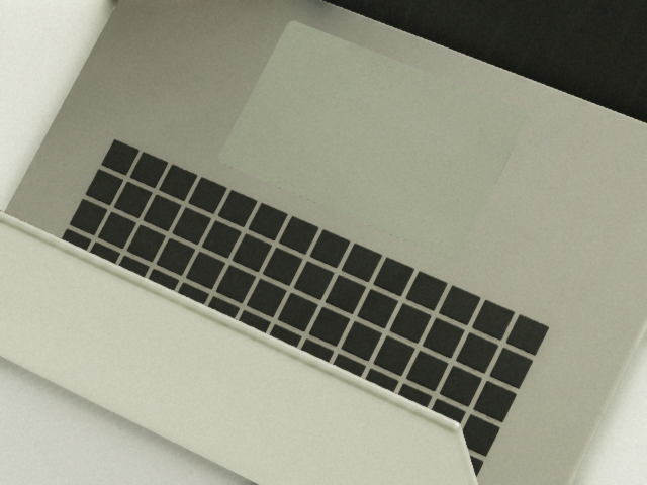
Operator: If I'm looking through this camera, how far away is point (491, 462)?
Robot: Close to 95.0 centimetres.
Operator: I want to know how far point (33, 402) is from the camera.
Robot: 104.3 centimetres.
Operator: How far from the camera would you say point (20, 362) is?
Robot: It's about 103.2 centimetres away.
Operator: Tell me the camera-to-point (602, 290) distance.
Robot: 96.1 centimetres from the camera.
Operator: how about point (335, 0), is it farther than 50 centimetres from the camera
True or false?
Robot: True.
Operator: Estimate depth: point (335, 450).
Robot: Around 84.5 centimetres.
